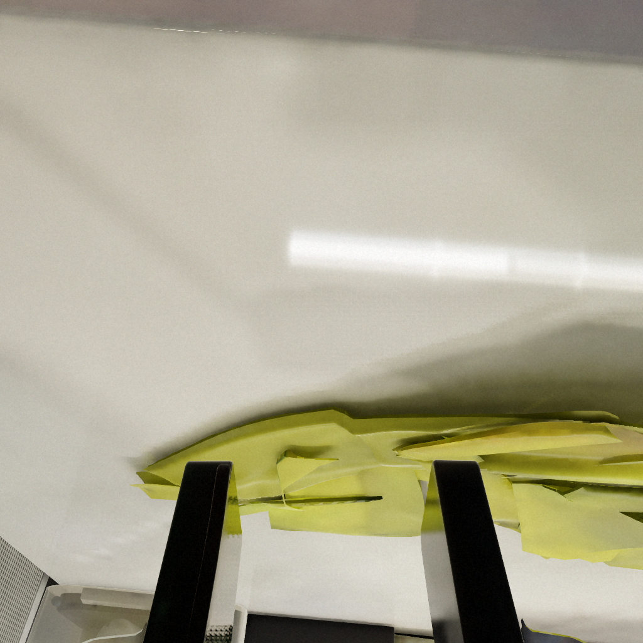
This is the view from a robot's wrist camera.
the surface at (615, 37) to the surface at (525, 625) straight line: 91 mm
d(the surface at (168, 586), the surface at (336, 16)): 89 mm
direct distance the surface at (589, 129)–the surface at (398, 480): 146 mm
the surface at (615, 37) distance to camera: 100 mm
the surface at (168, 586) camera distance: 78 mm
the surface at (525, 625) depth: 77 mm
